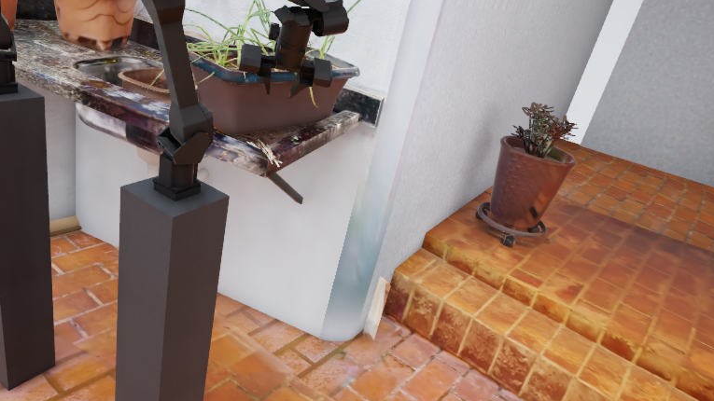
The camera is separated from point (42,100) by 1.27 metres.
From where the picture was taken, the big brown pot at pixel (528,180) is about 2.28 metres away.
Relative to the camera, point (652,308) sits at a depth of 2.14 metres.
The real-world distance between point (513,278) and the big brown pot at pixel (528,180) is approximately 0.45 metres.
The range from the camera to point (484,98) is 2.25 metres.
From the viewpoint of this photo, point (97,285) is 2.04 metres away.
